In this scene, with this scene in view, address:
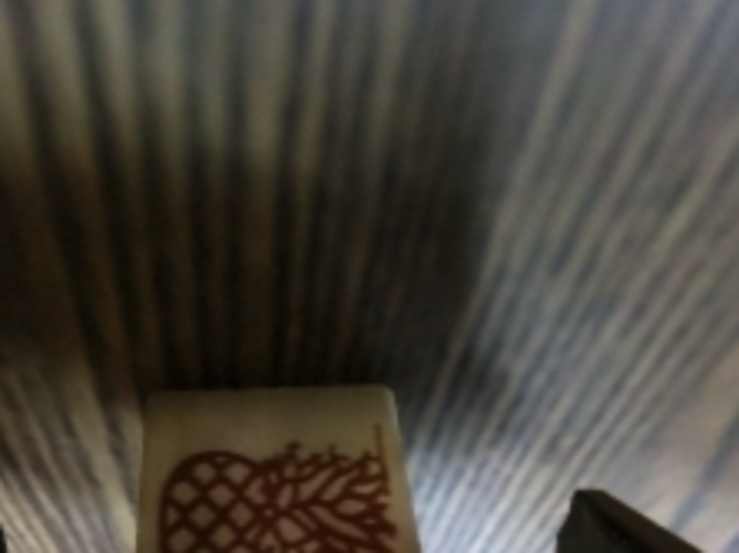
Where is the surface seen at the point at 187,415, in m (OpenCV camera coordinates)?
(-0.022, 0.016, 0.084)

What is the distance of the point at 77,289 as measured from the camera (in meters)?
0.071

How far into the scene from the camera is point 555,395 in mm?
98

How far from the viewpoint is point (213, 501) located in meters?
0.078

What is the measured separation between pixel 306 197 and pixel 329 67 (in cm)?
1.3

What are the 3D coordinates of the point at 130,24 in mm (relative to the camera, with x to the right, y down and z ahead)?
(-17, -18, 51)

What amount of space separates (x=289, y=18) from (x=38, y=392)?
2.24 inches

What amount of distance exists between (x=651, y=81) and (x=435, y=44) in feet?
0.057

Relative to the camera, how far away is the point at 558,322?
86mm

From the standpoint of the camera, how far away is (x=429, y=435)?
103 millimetres

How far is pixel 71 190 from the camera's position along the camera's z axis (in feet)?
0.200

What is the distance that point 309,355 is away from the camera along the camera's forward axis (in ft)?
0.279

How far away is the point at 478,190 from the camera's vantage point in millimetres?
69

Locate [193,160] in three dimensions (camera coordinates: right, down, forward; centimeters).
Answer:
(-1.5, -1.0, 6.1)

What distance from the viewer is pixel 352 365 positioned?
0.088 metres
